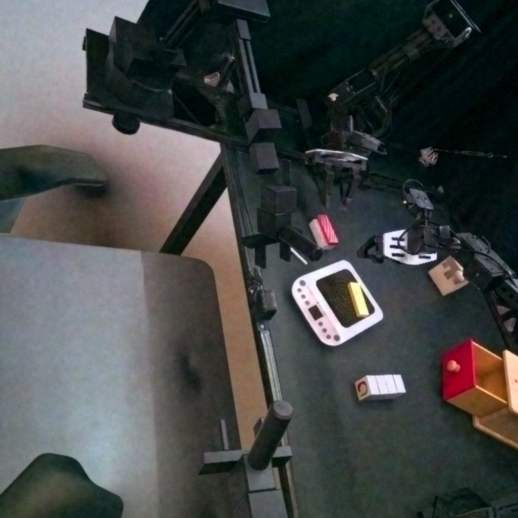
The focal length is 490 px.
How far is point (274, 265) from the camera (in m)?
0.98
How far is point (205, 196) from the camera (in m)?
1.41
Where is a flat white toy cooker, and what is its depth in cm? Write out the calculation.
Location: (312, 296)
Opposite edges: (316, 270), (355, 335)
Apparent size = sqrt((355 - 316)^2 + (335 - 270)^2) = 76 px
True size ≈ 15.3 cm
Depth = focal length * true size / apparent size = 490 * 15.3 / 76 = 98.6 cm
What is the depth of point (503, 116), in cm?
141.1
